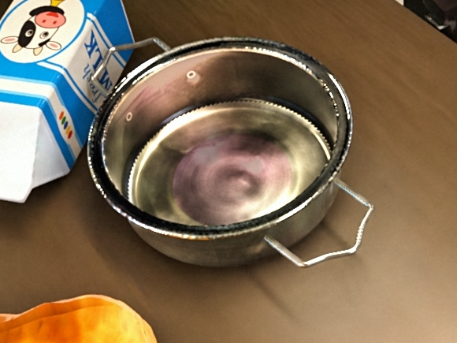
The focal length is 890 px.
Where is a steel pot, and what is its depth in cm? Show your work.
Position in the image: (241, 189)
Edge pixels: (87, 149), (348, 153)
Apparent size = √((348 - 87)² + (153 - 149)²) = 261 px
True size ≈ 9.7 cm
Depth = focal length · true size / apparent size = 890 · 9.7 / 261 = 33.1 cm
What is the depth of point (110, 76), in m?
0.388
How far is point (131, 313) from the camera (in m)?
0.288
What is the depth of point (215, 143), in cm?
37.1
